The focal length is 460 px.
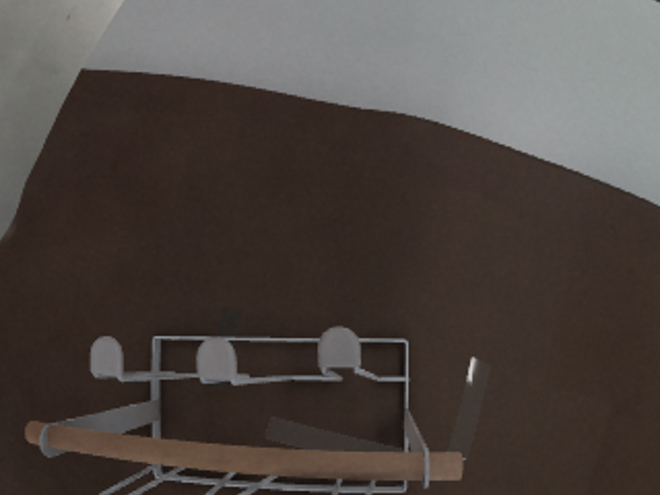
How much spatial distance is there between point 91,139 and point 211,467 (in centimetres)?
41.1

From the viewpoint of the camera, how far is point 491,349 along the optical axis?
382mm

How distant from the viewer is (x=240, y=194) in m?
0.437

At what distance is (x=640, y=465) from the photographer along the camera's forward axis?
0.338 metres

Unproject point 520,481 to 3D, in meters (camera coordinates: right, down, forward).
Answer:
(0.169, 0.206, 0.349)

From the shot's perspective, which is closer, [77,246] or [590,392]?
[590,392]

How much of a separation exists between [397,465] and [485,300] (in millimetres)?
230

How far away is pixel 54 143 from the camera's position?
47.7cm

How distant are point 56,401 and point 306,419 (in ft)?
0.873

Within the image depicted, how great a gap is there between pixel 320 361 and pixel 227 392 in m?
0.194

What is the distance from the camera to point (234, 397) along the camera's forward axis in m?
0.391

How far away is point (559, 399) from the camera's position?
0.364m

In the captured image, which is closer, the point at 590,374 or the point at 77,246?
the point at 590,374

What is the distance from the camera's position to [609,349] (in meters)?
0.370

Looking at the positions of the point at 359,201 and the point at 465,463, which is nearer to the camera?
the point at 465,463

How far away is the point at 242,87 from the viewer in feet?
1.535

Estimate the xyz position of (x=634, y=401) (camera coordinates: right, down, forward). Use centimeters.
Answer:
(28.9, 13.8, 35.5)

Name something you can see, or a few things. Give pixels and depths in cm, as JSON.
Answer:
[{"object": "white cup holder", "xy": [219, 366], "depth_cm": 23.7}]
